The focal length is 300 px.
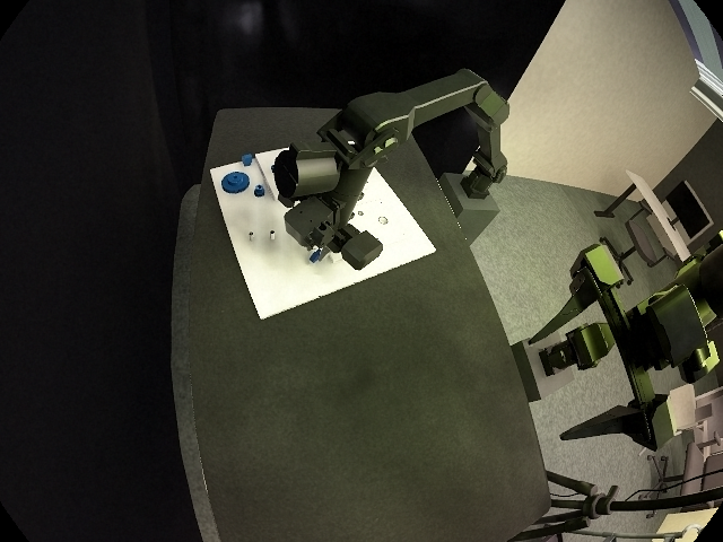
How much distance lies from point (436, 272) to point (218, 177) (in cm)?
51.5

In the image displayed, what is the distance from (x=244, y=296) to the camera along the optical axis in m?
0.472

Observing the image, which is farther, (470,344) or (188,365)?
(188,365)

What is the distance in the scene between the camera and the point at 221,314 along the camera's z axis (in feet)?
1.462

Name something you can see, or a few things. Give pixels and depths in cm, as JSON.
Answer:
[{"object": "light stand", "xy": [580, 522], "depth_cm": 29.4}]

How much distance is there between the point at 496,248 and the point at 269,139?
5.755 feet

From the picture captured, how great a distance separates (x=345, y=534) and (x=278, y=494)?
0.119m

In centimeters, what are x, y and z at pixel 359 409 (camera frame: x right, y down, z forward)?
(-0.3, 21.5, 42.4)

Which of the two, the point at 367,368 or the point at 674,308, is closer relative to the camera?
the point at 674,308

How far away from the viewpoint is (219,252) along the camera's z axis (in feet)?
1.640

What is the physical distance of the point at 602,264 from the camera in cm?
18.4

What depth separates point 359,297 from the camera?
20.64 inches

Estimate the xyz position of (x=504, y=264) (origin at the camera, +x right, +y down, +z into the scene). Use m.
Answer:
(0.996, -0.043, 1.896)

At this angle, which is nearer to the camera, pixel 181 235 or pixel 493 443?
pixel 493 443

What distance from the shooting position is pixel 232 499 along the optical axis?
0.305 m

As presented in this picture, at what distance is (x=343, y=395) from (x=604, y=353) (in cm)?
46.8

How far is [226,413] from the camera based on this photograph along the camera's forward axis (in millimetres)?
371

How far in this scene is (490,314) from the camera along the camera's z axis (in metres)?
0.576
